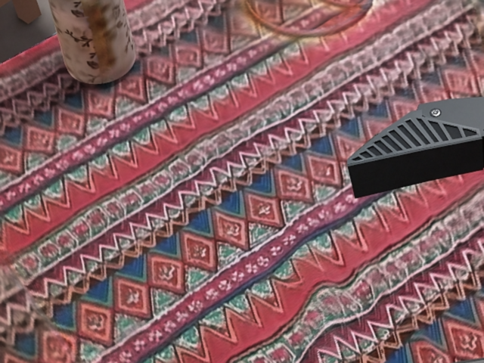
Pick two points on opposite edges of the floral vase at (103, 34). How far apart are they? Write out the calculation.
Physical size ≈ 6.8 cm
Edge pixels: (60, 45), (130, 28)
Size in the image = √((130 − 60)² + (45 − 28)²) = 72 px
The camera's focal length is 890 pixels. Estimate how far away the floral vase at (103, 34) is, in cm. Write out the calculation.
Distance = focal length × physical size / size in the image = 890 × 6.8 / 72 = 84.1 cm
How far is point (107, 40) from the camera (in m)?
0.831
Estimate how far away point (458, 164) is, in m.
0.433
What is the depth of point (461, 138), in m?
0.422
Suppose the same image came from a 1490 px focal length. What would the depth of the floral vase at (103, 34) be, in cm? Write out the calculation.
Distance = focal length × physical size / size in the image = 1490 × 6.8 / 72 = 140.7 cm
